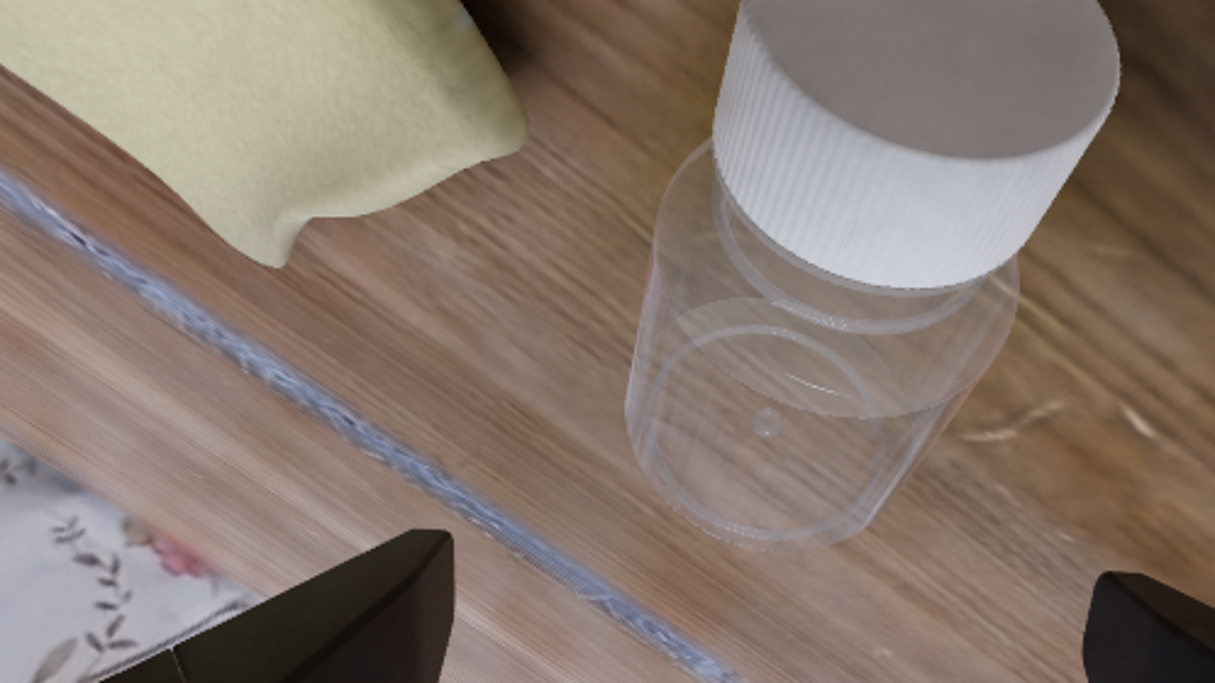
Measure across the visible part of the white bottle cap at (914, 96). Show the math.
Physical span ≈ 3.5 cm
Endpoints: (730, 50), (1092, 141)
Apparent span = √((1092 - 730)² + (141 - 50)²) = 373 px
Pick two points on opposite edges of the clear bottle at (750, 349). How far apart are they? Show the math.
Physical span ≈ 4.1 cm
Endpoints: (641, 311), (951, 421)
Apparent span = √((951 - 641)² + (421 - 311)²) = 329 px
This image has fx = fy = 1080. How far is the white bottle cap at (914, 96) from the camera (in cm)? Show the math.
Depth = focal length · physical span / apparent span = 1080 · 3.5 / 373 = 10.1 cm
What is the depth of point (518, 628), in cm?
39.0
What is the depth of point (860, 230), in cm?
10.3
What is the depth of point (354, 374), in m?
0.281
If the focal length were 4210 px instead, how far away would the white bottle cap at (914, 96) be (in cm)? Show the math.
Depth = focal length · physical span / apparent span = 4210 · 3.5 / 373 = 39.5 cm
